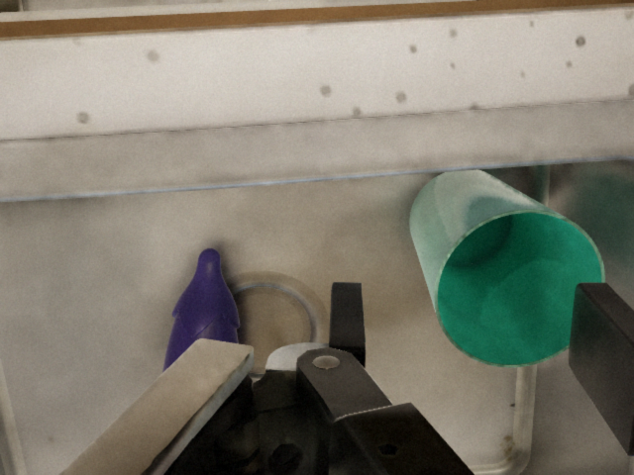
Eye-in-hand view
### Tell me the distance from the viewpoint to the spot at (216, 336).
24.8 cm

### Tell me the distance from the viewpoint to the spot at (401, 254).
26.5 cm

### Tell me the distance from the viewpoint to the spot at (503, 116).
17.9 cm

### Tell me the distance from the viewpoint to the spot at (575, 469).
25.5 cm

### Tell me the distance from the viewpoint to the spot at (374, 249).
26.4 cm

